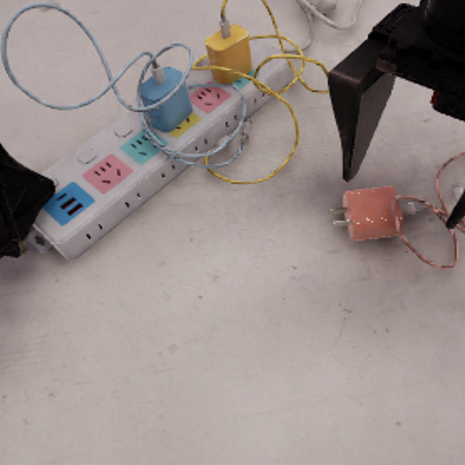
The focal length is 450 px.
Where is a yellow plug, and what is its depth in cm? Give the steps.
Location: (231, 47)
Edges: (209, 35), (252, 62)
Size in pixels = sqrt((252 - 209)^2 + (62 - 35)^2) = 51 px
Real size: about 5.0 cm
Distance from the camera = focal length * real size / size in pixels = 450 * 5.0 / 51 = 44.1 cm
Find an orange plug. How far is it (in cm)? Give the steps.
Location: (375, 218)
Edges: (360, 189), (366, 239)
Size in pixels = sqrt((366 - 360)^2 + (239 - 189)^2) = 50 px
Real size: about 4.3 cm
Distance from the camera = focal length * real size / size in pixels = 450 * 4.3 / 50 = 38.7 cm
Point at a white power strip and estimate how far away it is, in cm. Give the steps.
Location: (89, 171)
Edges: (29, 240), (149, 142)
Size in pixels = sqrt((149 - 29)^2 + (240 - 142)^2) = 155 px
Real size: about 13.7 cm
Distance from the camera = focal length * real size / size in pixels = 450 * 13.7 / 155 = 39.8 cm
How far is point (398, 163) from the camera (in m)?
0.437
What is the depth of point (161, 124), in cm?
41.6
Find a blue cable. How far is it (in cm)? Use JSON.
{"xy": [47, 5], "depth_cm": 29.8}
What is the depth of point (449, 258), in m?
0.379
